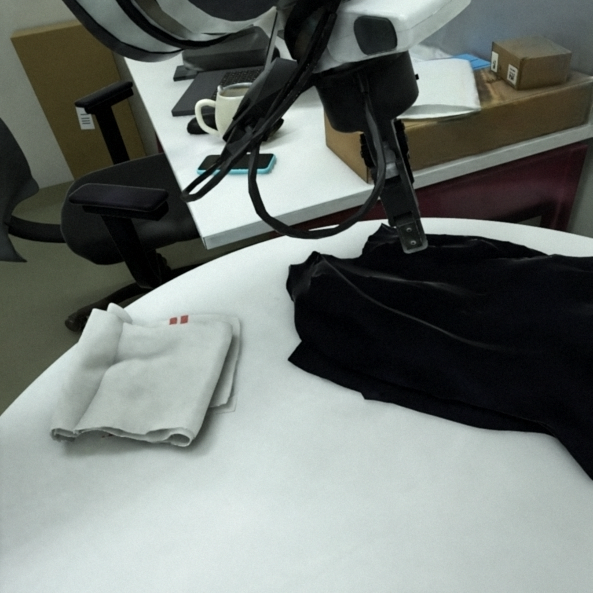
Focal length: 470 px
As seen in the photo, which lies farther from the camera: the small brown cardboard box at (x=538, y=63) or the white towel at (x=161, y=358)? small brown cardboard box
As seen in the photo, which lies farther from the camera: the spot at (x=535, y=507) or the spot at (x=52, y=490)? spot at (x=52, y=490)
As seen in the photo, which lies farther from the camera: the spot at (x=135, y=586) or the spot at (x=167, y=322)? spot at (x=167, y=322)
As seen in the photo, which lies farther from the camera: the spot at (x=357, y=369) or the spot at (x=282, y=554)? spot at (x=357, y=369)
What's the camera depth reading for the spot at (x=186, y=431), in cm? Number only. 43
